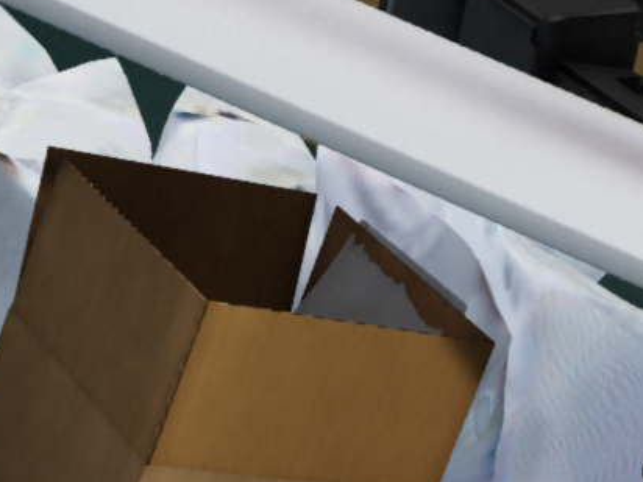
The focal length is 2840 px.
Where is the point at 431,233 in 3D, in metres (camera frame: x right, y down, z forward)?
(0.064, -0.005, 1.648)

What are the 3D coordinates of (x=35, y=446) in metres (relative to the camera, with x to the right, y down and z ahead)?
(-0.148, 0.106, 1.476)

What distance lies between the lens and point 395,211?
1.665m

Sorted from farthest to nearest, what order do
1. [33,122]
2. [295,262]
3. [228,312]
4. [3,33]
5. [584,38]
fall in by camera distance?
[3,33]
[33,122]
[584,38]
[295,262]
[228,312]

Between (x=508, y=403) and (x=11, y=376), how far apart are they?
439mm

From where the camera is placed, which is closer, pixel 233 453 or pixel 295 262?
pixel 233 453

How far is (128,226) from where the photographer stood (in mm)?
1428

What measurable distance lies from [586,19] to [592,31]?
0.012 metres

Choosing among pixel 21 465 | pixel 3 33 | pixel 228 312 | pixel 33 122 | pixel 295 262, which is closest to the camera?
pixel 228 312

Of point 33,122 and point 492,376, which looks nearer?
point 492,376

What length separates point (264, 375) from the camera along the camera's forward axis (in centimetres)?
139.3

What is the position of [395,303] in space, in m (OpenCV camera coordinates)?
(0.040, 0.034, 1.526)

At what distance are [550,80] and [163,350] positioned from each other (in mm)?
465

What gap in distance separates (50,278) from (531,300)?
1.462ft

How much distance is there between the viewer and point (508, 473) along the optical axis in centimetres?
182.4

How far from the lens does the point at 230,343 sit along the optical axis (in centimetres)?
137.5

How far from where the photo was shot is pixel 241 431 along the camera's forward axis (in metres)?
1.401

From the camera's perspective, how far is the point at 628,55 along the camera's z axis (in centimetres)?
180.2

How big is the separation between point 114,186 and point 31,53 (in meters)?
0.584

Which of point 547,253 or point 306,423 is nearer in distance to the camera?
point 306,423

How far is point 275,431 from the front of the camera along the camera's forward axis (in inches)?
55.56

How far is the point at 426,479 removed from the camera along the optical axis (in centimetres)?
147.2

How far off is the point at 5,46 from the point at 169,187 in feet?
1.850
